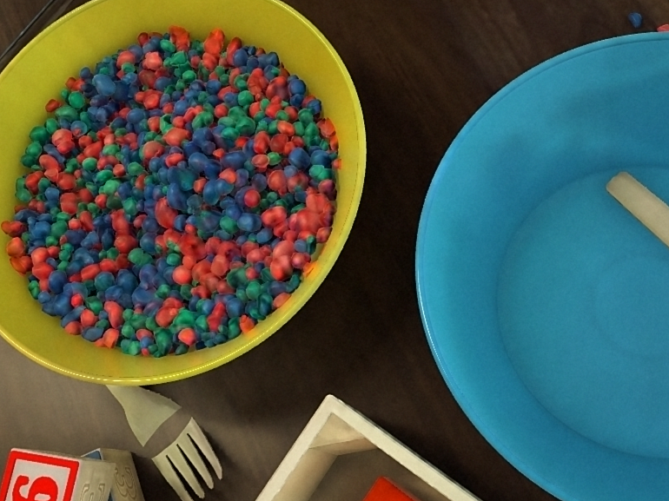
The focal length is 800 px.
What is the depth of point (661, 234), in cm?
31.3
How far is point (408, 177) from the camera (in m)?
0.368
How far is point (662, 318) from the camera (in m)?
0.321
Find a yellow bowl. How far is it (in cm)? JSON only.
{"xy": [51, 66], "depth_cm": 36.2}
